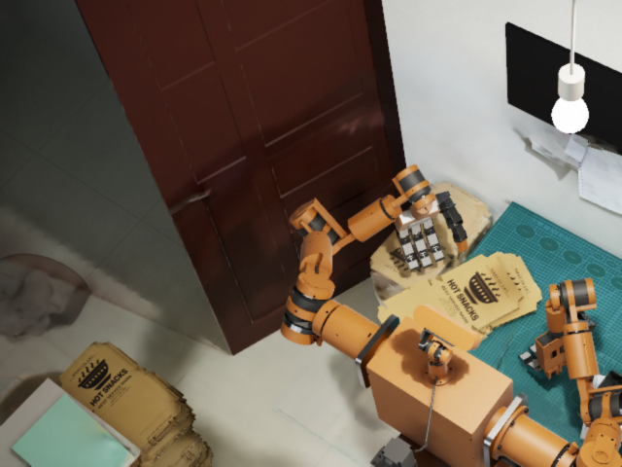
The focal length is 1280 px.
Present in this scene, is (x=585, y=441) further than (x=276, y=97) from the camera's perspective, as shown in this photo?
No

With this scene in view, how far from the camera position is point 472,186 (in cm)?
394.4

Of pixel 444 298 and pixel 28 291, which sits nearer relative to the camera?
pixel 444 298

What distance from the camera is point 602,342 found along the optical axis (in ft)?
11.685

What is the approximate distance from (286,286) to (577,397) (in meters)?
1.289

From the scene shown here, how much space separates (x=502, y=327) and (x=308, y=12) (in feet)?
3.416

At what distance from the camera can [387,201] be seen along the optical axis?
3335 millimetres

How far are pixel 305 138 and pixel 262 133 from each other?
0.169 m

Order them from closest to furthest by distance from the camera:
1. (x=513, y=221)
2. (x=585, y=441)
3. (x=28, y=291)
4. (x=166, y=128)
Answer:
(x=585, y=441), (x=166, y=128), (x=513, y=221), (x=28, y=291)

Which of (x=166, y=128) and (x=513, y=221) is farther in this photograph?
(x=513, y=221)

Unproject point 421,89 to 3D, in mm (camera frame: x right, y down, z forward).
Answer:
(320, -415, 3700)

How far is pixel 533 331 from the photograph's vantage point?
361.2 cm

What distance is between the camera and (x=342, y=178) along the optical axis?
4.147 meters

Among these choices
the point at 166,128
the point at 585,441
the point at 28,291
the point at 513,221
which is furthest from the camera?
the point at 28,291

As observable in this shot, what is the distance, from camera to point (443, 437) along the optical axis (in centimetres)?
295.6

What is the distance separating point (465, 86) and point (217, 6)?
0.734m

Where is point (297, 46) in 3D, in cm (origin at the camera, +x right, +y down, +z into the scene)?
(-3.7, -52.2, 356.6)

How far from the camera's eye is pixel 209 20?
330.9 centimetres

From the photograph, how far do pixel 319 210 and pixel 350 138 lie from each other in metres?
0.686

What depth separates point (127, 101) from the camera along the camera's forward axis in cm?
337.2

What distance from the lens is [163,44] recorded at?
10.810 ft

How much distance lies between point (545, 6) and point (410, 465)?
3.704 feet

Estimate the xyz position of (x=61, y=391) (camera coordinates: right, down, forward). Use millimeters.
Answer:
(-766, 485, 3925)
